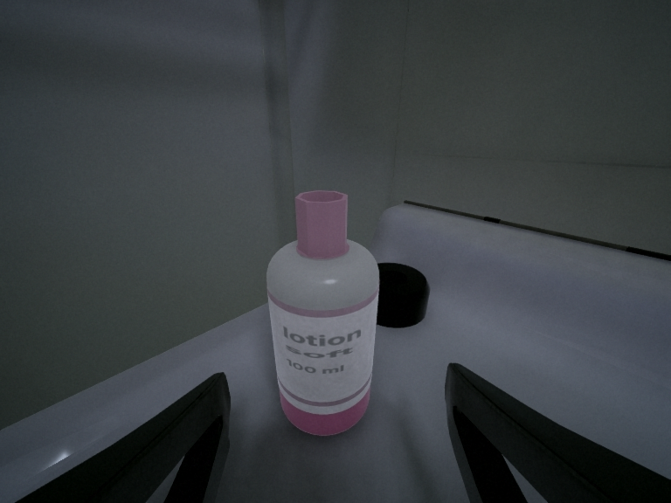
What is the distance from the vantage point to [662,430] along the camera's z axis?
12.2cm

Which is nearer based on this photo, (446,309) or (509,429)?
(509,429)

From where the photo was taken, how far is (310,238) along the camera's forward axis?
0.310ft

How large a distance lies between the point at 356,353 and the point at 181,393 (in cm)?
9.5

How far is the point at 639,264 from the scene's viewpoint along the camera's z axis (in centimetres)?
16.0

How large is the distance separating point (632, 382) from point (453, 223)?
13.4 centimetres

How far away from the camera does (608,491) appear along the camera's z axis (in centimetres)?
4.0

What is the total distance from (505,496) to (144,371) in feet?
0.508

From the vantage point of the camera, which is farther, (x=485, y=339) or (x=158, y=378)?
(x=485, y=339)

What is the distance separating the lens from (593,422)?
12.6 centimetres

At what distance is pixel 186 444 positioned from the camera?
2.54 inches

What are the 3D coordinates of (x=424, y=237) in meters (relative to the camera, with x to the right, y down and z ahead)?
(0.075, -0.012, 0.234)

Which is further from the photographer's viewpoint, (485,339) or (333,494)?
(485,339)

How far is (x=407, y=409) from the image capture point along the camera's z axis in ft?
0.430

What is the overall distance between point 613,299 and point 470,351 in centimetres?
8.4

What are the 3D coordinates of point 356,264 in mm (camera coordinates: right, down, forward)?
(7, 4, 96)

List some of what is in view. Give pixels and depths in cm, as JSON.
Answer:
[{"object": "white pink lotion bottle", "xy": [309, 334], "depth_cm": 9.5}]

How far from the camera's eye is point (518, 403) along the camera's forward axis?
6.6 centimetres
